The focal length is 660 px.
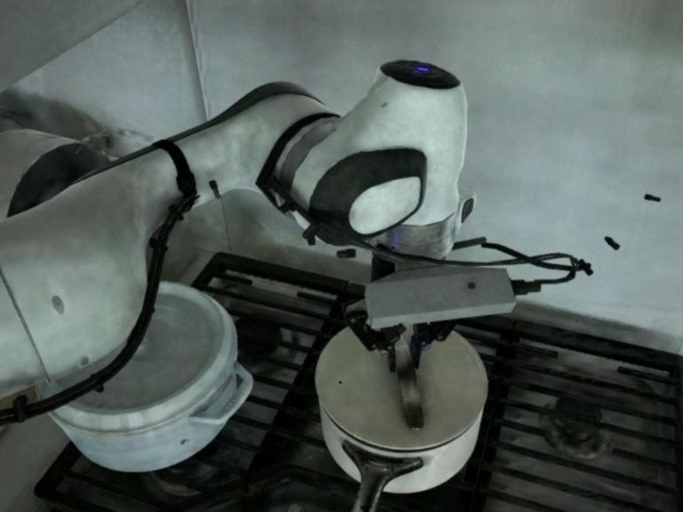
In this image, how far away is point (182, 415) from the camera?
76.2cm

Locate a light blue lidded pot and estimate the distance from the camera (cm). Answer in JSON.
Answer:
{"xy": [209, 419], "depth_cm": 76.6}

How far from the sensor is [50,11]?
2.281ft

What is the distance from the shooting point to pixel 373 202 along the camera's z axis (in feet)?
1.713

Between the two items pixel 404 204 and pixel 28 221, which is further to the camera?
pixel 404 204

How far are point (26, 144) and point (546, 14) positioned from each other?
771mm

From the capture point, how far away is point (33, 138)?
1046 mm

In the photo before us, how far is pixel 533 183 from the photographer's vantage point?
0.906 metres

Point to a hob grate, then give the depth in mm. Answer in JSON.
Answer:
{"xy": [488, 467], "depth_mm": 822}

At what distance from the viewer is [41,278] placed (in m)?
0.404

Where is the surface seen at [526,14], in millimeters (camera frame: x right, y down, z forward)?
(216, -282, 770)

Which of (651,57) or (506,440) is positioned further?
(506,440)

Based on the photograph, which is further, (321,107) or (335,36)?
(335,36)

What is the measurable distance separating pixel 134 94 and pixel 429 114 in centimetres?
70.9

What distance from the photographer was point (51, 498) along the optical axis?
0.811m

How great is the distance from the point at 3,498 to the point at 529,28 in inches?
34.59

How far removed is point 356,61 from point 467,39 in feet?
0.503

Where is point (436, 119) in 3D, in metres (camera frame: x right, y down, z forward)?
(0.077, -0.111, 0.537)

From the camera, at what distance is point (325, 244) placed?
43.97 inches
